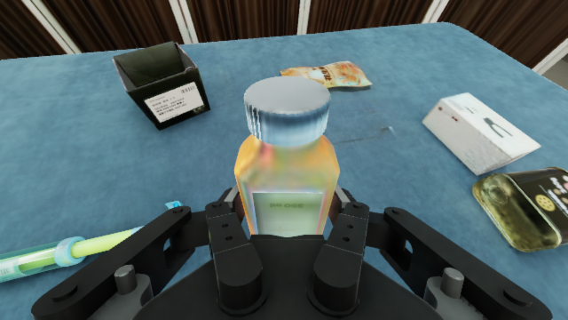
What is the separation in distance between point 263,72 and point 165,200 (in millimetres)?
337

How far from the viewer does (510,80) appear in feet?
1.521

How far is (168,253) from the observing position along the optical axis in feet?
0.320

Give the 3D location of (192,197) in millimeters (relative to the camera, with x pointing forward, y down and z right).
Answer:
(274, 53, -129)

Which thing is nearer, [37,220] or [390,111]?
[37,220]

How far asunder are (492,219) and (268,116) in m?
0.362

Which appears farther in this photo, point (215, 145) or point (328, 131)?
point (328, 131)

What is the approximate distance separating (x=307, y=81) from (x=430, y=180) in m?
0.305

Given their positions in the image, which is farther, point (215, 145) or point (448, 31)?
point (448, 31)

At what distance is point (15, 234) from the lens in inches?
9.49

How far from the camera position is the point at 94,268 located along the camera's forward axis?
0.064 metres

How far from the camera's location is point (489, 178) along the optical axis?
0.883ft

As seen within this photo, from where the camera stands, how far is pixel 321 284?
1.97 inches

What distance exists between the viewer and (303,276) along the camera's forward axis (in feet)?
0.202

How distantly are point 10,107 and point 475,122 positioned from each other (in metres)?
0.810

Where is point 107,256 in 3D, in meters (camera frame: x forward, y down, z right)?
(0.069, 0.034, -0.062)

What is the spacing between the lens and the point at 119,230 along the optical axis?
9.72 inches
